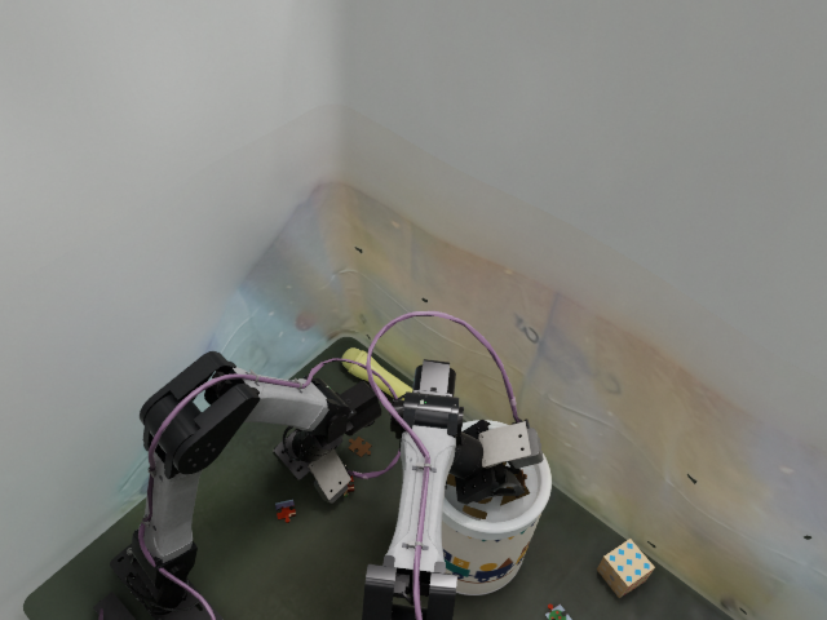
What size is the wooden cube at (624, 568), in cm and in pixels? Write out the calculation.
Physical size ≈ 7.4 cm
Endpoints: (607, 582), (643, 554)
Size in the image = √((643 - 607)² + (582 - 554)²) = 46 px
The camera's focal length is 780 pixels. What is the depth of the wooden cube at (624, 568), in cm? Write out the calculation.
Depth = focal length · physical size / size in the image = 780 · 7.4 / 46 = 125.5 cm
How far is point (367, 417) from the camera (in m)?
1.230
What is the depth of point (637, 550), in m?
1.229
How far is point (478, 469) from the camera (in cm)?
103.8
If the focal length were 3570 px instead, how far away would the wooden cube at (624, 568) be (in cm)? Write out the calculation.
Depth = focal length · physical size / size in the image = 3570 · 7.4 / 46 = 574.3 cm
